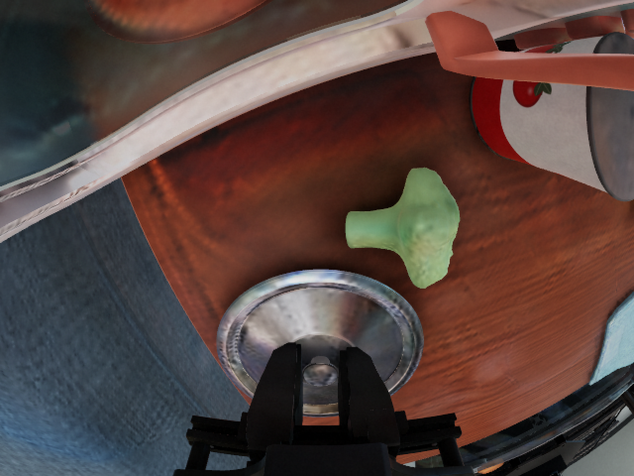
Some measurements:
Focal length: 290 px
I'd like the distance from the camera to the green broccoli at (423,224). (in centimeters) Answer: The depth is 8.2cm.
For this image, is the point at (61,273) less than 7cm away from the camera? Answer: Nope
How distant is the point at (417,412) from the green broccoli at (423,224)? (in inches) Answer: Just about 6.0in.
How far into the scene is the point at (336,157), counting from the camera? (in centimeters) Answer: Looks like 10.4cm.
